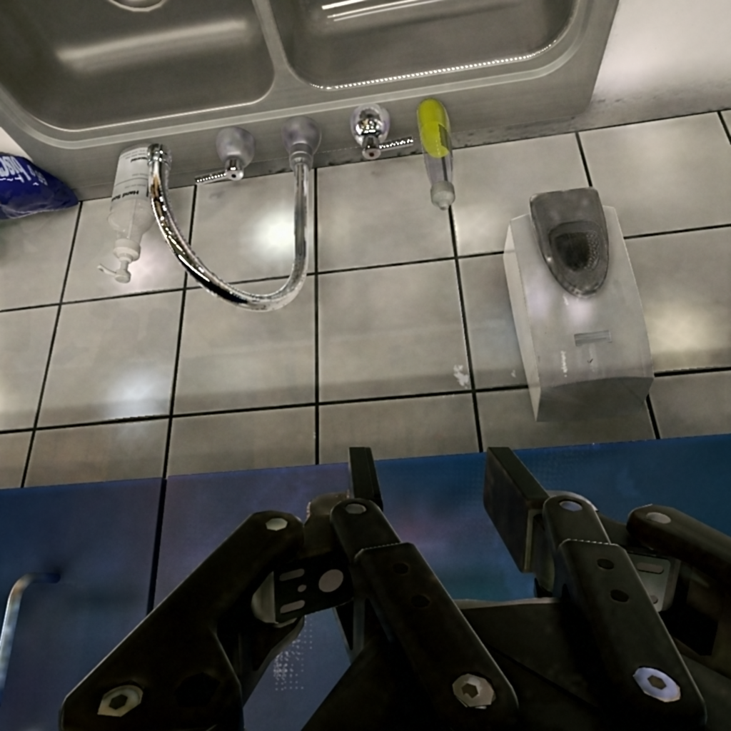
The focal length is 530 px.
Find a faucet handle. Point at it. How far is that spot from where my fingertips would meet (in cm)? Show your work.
Where the fingertips would meet: pixel (426, 474), depth ≈ 17.4 cm
Faucet handle: pixel (372, 145), depth ≈ 73.5 cm
Ahead = object depth − fingertip depth = 73.5 − 17.4 = 56.1 cm
Right of the fingertips ≈ -1.1 cm
Down from the fingertips ≈ -33.9 cm
Straight-line distance = √(ahead² + right² + down²) = √(56.1² + (-1.1)² + (-33.9)²) = 65.6 cm
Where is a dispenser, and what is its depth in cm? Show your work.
Position in the image: (577, 218)
Edge pixels: (538, 249), (608, 238)
Span in pixels = √((608 − 538)² + (249 − 238)²) = 71 px
True span ≈ 7.9 cm
Distance from the camera = focal length × true span ÷ span in pixels = 530 × 7.9 ÷ 71 = 59.0 cm
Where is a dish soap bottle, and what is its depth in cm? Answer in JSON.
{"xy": [437, 168], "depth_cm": 70.2}
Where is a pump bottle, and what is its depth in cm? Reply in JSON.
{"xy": [132, 208], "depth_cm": 74.1}
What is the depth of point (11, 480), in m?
0.718
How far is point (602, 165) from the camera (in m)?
0.776
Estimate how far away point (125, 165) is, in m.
0.779
